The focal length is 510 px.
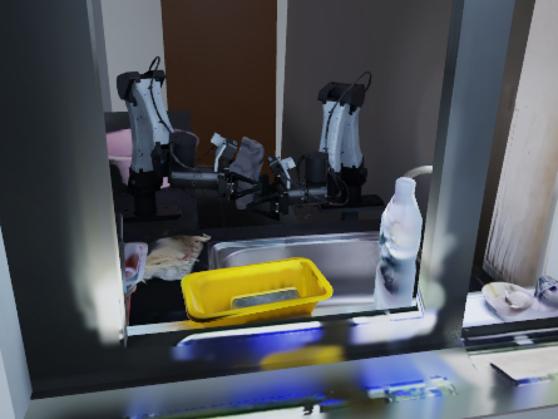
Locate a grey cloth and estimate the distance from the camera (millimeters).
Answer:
[255,151], 1137 millimeters

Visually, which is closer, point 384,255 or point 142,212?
point 384,255

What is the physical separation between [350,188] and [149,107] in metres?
0.643

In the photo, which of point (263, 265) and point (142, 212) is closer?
point (263, 265)

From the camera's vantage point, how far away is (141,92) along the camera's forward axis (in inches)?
48.65

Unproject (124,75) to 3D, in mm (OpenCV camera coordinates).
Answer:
(-382, -330, 1256)

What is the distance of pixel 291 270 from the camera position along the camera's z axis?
870 millimetres

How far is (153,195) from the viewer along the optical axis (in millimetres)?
1464

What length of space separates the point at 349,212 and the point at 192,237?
50.0cm

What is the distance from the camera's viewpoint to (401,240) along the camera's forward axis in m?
0.767

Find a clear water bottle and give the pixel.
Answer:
(403, 227)

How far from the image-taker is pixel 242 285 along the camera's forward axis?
2.782 feet

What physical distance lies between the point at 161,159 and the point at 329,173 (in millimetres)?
410

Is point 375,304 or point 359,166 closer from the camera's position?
point 375,304

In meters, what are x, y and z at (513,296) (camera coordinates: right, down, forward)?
(0.404, 0.150, 0.869)

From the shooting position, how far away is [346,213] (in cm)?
158.3

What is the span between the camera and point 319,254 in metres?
1.386

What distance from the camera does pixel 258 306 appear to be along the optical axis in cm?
74.8

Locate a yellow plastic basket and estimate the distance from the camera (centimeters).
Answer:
[203, 307], 82.6 centimeters

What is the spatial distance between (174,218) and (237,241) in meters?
0.234

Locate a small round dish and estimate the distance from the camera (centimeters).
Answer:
(513, 301), 85.5 centimeters
